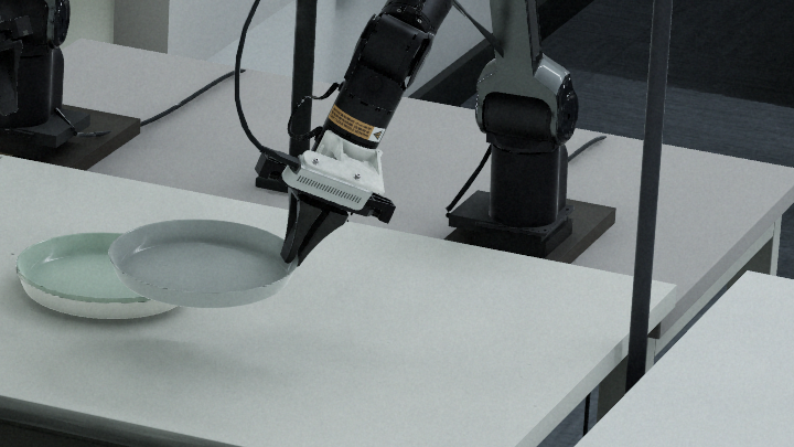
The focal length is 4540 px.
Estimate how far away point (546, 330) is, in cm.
453.2
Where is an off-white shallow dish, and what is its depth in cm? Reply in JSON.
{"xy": [66, 306], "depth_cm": 448.9}
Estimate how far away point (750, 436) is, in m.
4.296
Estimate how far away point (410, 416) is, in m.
4.310
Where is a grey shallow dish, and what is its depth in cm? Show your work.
Position in the image: (168, 259)
Endpoints: (111, 263), (297, 263)
Size in pixels = 297 − 111 = 186 px
True size ≈ 18.1 cm
Distance = focal length × true size ÷ size in pixels = 4540 × 18.1 ÷ 186 = 441.8 cm
